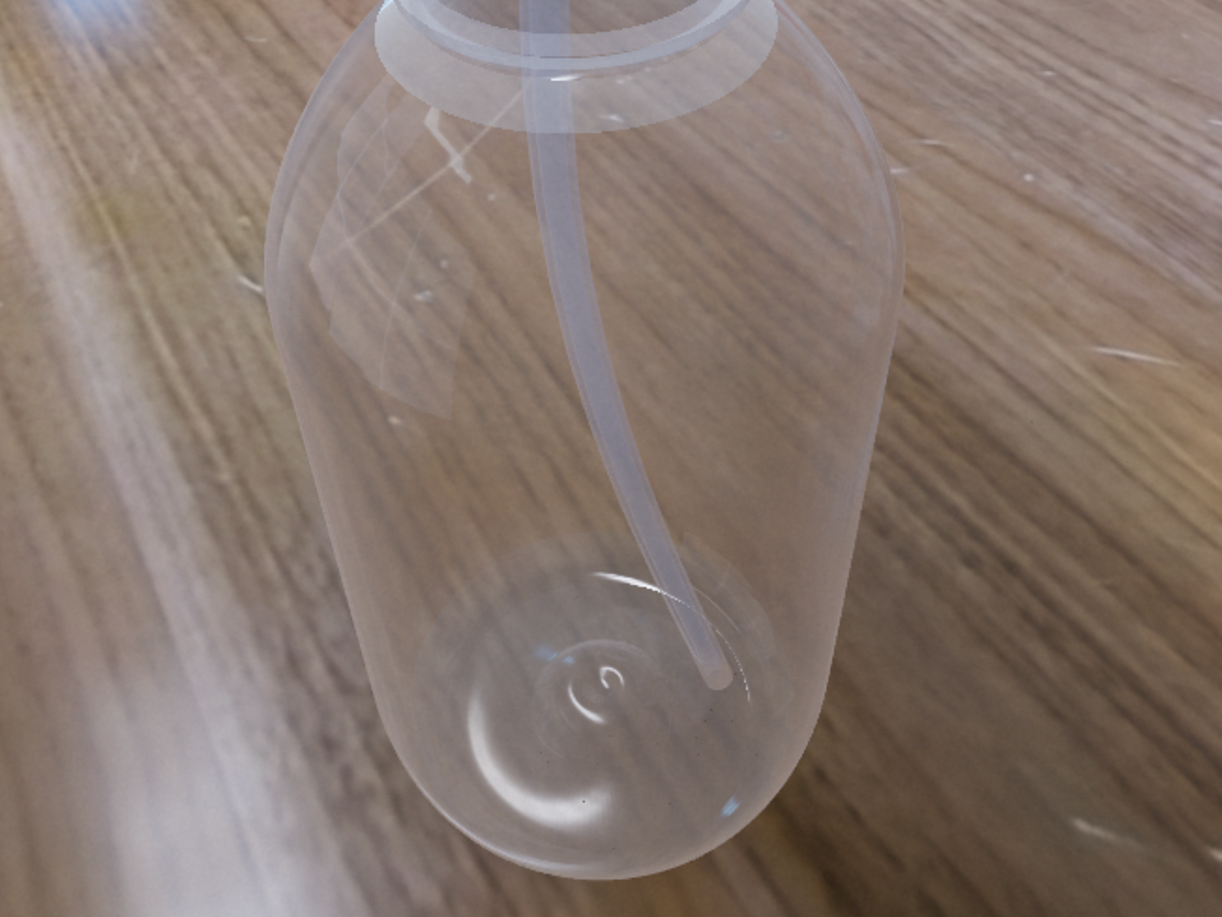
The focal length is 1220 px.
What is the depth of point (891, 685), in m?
0.185
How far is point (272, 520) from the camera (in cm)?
20.9
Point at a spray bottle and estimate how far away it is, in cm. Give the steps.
Location: (544, 539)
Edges: (296, 416), (882, 403)
Apparent size = sqrt((882 - 296)^2 + (416 - 403)^2) = 586 px
True size: about 5.2 cm
Distance from the camera = focal length * true size / apparent size = 1220 * 5.2 / 586 = 10.8 cm
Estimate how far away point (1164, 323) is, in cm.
23.9
